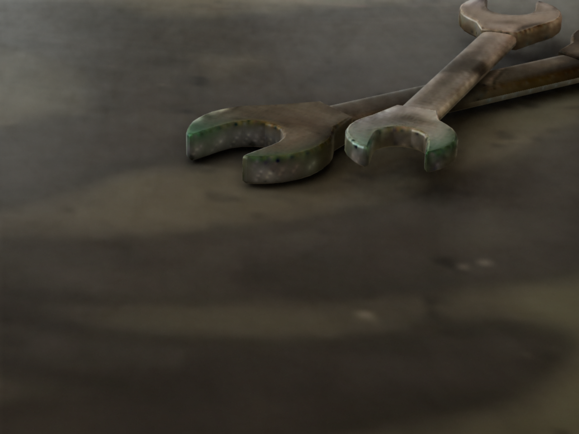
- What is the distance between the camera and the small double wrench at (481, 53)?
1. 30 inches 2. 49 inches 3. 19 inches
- 3.
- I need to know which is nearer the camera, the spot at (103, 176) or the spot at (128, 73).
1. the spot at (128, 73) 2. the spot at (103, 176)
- 2.
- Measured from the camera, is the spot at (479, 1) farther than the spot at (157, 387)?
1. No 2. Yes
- 2.
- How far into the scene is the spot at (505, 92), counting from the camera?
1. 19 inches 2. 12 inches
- 1.
